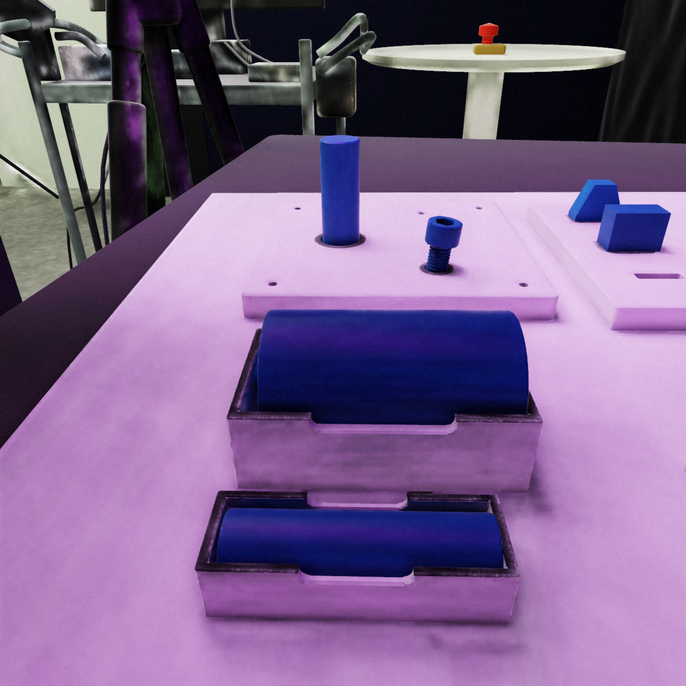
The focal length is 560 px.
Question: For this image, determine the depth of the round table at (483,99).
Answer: around 145 cm

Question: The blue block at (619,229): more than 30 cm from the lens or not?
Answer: nope

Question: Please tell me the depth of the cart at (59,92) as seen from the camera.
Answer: around 111 cm

